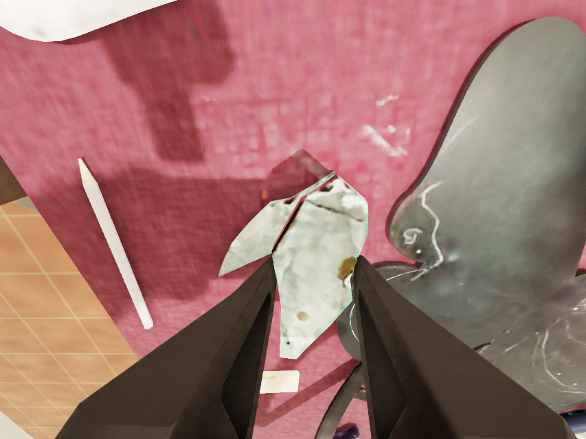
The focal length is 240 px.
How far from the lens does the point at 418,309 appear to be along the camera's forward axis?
0.063 m

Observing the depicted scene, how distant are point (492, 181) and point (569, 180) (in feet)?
0.128

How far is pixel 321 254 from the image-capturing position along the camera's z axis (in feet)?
0.339

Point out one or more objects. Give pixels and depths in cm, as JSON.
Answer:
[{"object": "large grey shard", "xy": [331, 208], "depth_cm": 9.4}, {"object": "white pencil", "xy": [99, 207], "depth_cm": 14.6}, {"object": "paper strip", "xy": [277, 382], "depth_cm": 22.1}]

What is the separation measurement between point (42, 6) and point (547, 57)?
0.191 m

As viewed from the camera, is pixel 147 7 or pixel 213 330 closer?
pixel 213 330

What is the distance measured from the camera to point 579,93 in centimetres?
9.5

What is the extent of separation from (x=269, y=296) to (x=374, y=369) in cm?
4.8

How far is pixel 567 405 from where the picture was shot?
200mm

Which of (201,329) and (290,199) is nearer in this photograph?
(201,329)

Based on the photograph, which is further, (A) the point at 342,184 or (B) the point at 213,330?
(A) the point at 342,184

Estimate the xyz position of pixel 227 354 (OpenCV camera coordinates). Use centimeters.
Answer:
(-1.5, 3.2, 5.9)

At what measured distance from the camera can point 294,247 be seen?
0.103 m

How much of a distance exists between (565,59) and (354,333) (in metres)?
0.187

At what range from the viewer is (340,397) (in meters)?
0.196

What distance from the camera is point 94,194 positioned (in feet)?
0.469

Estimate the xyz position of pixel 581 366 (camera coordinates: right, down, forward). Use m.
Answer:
(0.232, 0.119, 0.174)

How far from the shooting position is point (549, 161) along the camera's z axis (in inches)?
4.29
